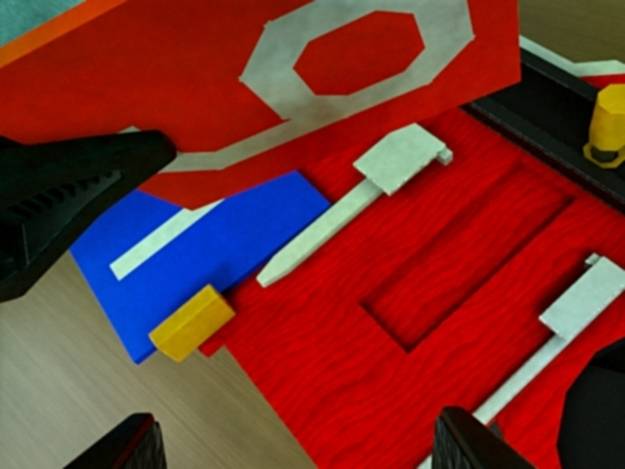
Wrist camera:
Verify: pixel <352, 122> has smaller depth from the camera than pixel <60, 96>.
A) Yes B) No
B) No
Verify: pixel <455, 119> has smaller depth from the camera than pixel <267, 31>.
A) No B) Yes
A) No
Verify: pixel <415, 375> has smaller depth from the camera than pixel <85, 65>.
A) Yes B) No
B) No
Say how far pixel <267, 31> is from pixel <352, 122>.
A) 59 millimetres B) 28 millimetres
A) 59 millimetres
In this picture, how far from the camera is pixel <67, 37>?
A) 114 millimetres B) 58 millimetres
A) 114 millimetres
